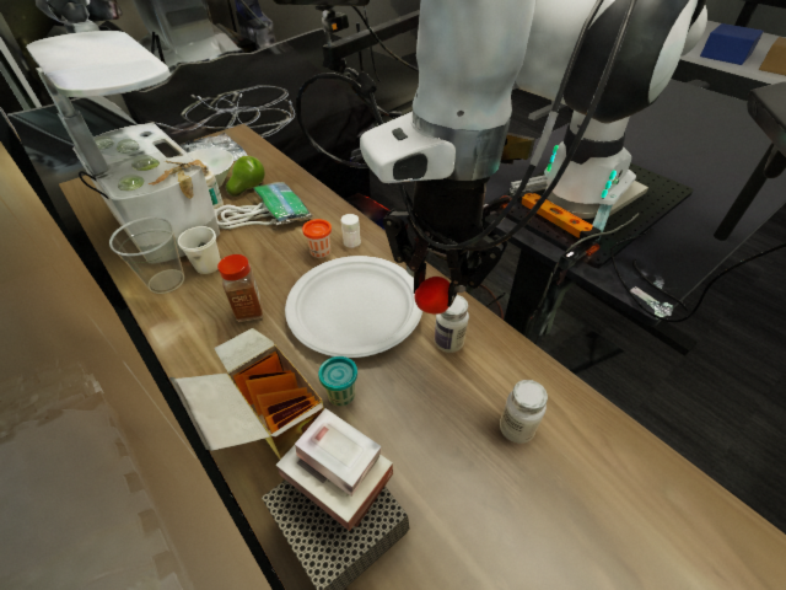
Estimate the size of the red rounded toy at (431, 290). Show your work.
Real size ≈ 4.4 cm
Edges: (430, 313), (432, 276)
Size in pixels = √((432 - 430)² + (313 - 276)²) = 37 px
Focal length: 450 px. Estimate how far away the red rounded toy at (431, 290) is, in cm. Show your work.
Distance from the camera = focal length · real size / size in pixels = 450 · 4.4 / 37 = 53.5 cm
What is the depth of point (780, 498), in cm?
154.0
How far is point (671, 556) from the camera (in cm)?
48.3
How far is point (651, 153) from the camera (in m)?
1.28
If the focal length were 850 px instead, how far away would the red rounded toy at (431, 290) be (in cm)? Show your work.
Distance from the camera = focal length · real size / size in pixels = 850 · 4.4 / 37 = 101.1 cm
